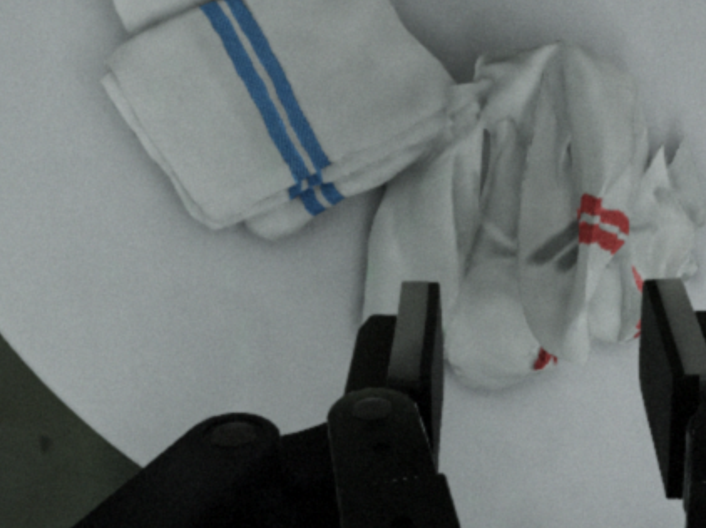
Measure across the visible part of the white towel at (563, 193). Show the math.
Physical size: about 21.3 cm
Edges: (450, 365), (639, 80)
Size in the image = sqrt((639 - 450)^2 + (365 - 80)^2) = 342 px
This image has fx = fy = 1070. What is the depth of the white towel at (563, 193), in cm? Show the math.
Distance = focal length * physical size / size in the image = 1070 * 21.3 / 342 = 66.6 cm
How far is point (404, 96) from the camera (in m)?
0.650
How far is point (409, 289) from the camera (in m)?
0.178
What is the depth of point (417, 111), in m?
0.644
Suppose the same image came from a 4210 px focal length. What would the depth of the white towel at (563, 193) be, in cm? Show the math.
Distance = focal length * physical size / size in the image = 4210 * 21.3 / 342 = 262.2 cm
